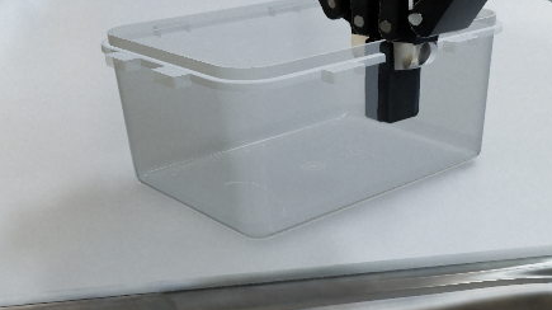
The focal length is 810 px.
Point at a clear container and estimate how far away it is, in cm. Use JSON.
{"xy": [279, 137], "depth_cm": 34.0}
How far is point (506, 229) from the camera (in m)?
0.373
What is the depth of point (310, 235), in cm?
36.9
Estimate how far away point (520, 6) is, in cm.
85.8
